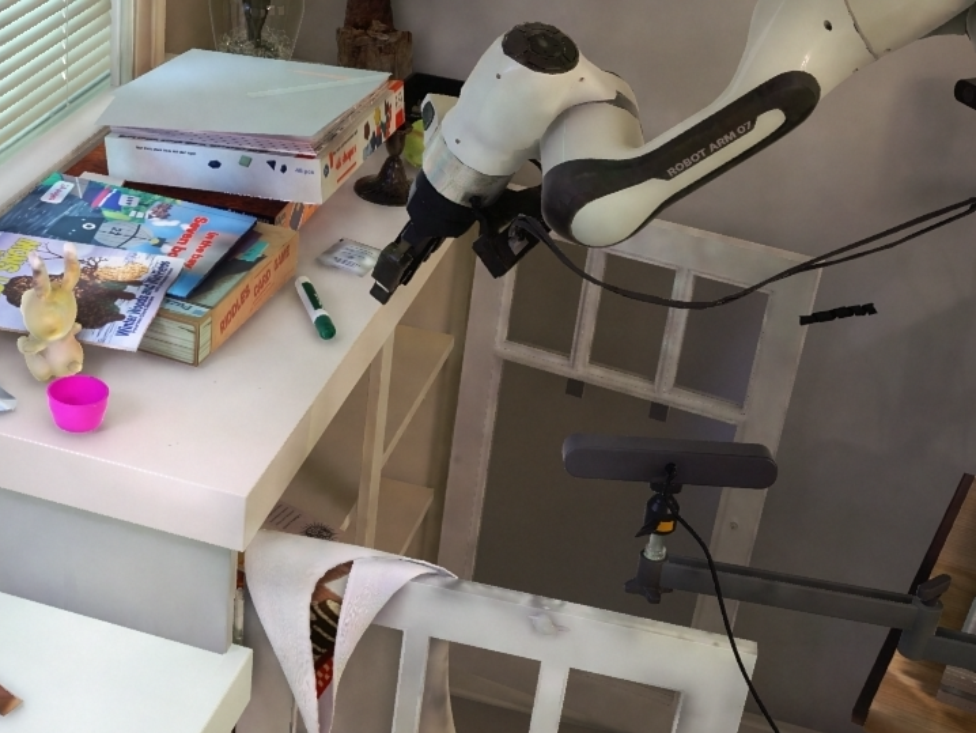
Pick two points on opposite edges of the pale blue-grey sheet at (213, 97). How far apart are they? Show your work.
Real size ≈ 30.1 cm
Endpoints: (119, 87), (361, 114)
Apparent size = √((361 − 119)² + (114 − 87)²) = 244 px
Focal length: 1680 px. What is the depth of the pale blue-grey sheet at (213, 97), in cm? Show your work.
Depth = focal length × real size ÷ apparent size = 1680 × 30.1 ÷ 244 = 207.2 cm
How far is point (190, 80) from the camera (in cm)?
202.7
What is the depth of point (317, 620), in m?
1.635
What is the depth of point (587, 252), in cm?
239.7
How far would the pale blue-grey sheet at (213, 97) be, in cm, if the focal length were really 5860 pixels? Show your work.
Depth = focal length × real size ÷ apparent size = 5860 × 30.1 ÷ 244 = 722.9 cm
